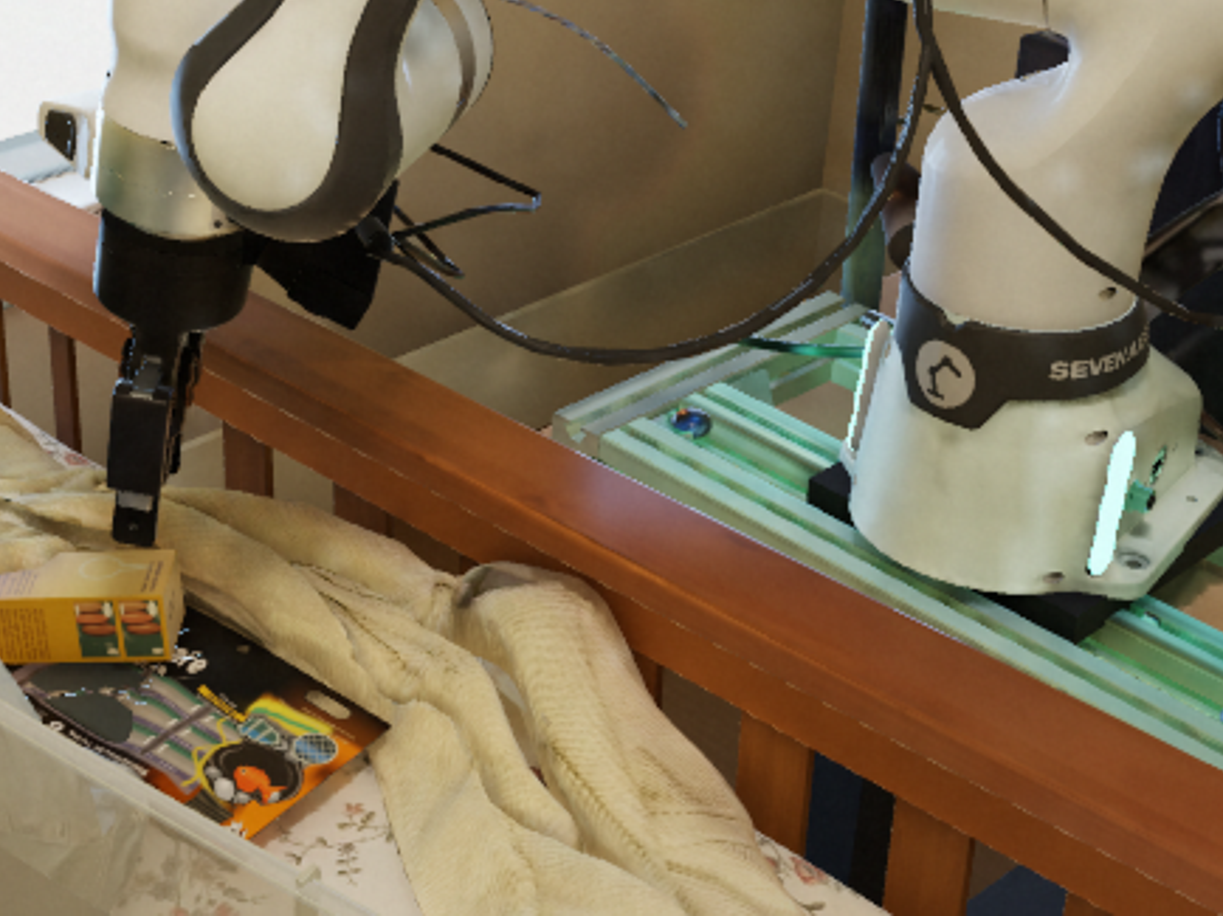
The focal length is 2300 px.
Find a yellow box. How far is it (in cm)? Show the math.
Location: (108, 598)
Endpoints: (62, 552), (64, 662)
Size in the image = sqrt((64 - 62)**2 + (662 - 552)**2) = 110 px
Physical size ~ 6.0 cm
Distance = focal length * physical size / size in the image = 2300 * 6.0 / 110 = 125.5 cm
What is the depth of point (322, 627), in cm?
120.4
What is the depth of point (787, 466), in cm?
130.9
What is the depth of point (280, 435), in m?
1.35
